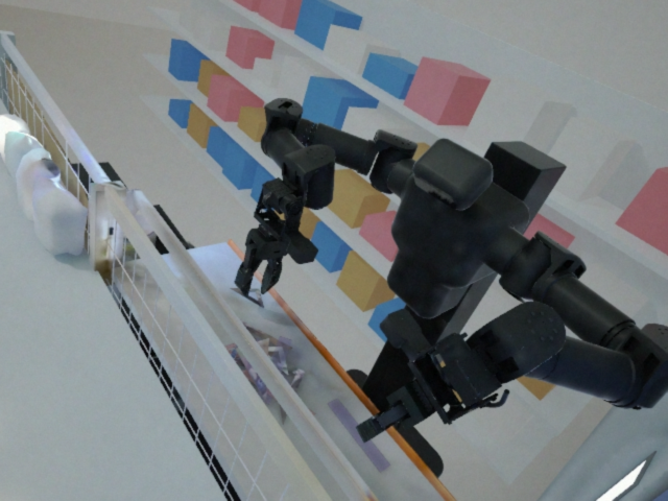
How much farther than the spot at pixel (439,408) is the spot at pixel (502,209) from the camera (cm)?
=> About 37.7 cm.
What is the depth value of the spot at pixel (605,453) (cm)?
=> About 155.5 cm.
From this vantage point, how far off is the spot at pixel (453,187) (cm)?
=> About 92.8 cm.
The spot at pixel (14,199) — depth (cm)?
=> About 110.0 cm.
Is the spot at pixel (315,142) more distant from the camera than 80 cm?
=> Yes.
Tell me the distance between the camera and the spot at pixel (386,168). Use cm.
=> About 117.1 cm.
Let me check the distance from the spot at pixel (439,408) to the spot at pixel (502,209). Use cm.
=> About 54.3 cm.
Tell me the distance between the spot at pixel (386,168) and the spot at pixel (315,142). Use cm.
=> About 19.4 cm.
